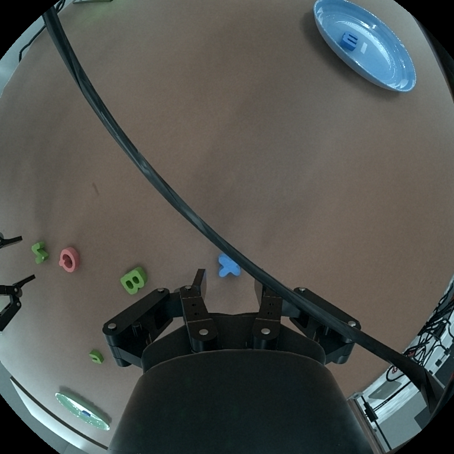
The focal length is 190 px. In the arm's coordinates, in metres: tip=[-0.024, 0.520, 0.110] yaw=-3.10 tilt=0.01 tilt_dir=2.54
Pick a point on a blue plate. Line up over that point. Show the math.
Blue plate: at (367, 64)
Going straight down, the gripper lands at: (230, 268)
Offset right in the image ~ 0.209 m
Offset up in the image ~ 0.290 m
Image right, in the arm's axes = (cos(yaw), sin(yaw)) = (cos(-3.10), sin(-3.10)) = (-0.999, -0.042)
Image up, in the arm's axes = (-sin(yaw), cos(yaw)) = (0.042, -0.999)
Move = offset right * image right + offset up * image up = 0.209 * (-0.999, -0.042) + 0.290 * (0.042, -0.999) = (-0.197, -0.298) m
New position = tip + move = (-0.024, 0.520) + (-0.197, -0.298) = (-0.221, 0.222) m
Distance to move = sqrt((-0.197)**2 + (-0.298)**2) = 0.357 m
Lined up to begin with (within 0.02 m)? 0.357 >= 0.02, so no
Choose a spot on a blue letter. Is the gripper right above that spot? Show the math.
Blue letter: at (344, 41)
Going straight down, the gripper lands at: (230, 268)
Offset right in the image ~ 0.165 m
Offset up in the image ~ 0.311 m
Image right, in the arm's axes = (cos(yaw), sin(yaw)) = (cos(-3.10), sin(-3.10)) = (-0.999, -0.042)
Image up, in the arm's axes = (-sin(yaw), cos(yaw)) = (0.042, -0.999)
Move = offset right * image right + offset up * image up = 0.165 * (-0.999, -0.042) + 0.311 * (0.042, -0.999) = (-0.152, -0.318) m
New position = tip + move = (-0.024, 0.520) + (-0.152, -0.318) = (-0.176, 0.202) m
Distance to move = sqrt((-0.152)**2 + (-0.318)**2) = 0.352 m
Lined up (within 0.02 m)? 0.352 >= 0.02, so no
